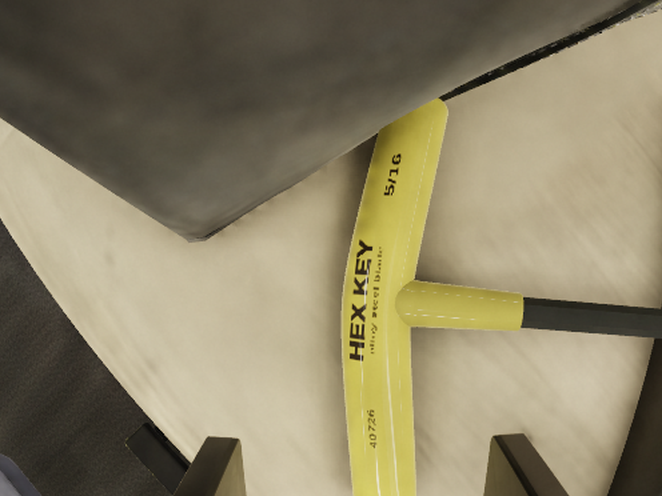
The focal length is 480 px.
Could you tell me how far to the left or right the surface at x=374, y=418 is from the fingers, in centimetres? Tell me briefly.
Maybe 0.3 cm to the right.
